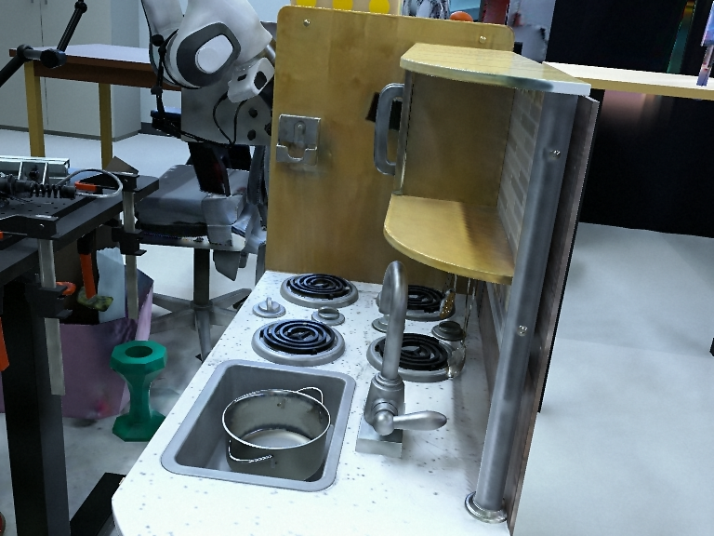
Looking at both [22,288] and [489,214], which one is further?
[22,288]

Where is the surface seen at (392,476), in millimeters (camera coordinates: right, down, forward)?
(38, 221, 743)

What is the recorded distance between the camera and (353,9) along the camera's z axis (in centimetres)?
116.3

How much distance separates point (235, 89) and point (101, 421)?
1.003m

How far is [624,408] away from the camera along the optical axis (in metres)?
2.064

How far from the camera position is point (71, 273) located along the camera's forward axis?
1.685 m

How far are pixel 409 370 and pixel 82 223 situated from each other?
513 millimetres

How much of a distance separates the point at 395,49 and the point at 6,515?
47.23 inches

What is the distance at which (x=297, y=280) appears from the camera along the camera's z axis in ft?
3.950

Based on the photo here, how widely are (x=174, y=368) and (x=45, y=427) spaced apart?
94.4 centimetres

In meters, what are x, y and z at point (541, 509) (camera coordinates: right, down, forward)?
(0.421, 0.551, 1.599)

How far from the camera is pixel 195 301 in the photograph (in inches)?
84.50

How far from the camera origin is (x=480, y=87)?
0.839 m

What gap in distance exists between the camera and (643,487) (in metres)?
1.712

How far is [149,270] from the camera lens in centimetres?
277.7

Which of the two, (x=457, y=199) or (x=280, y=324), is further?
(x=280, y=324)

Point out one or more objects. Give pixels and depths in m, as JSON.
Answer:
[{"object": "tap spout", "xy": [399, 300], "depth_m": 0.761}, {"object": "faucet handle", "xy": [416, 422], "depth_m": 0.750}, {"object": "silver pot", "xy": [289, 417], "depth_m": 0.907}, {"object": "pale blue sheet", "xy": [112, 260], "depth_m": 1.672}, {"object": "hanging metal disc", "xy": [459, 363], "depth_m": 0.838}]

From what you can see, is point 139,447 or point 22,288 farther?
point 139,447
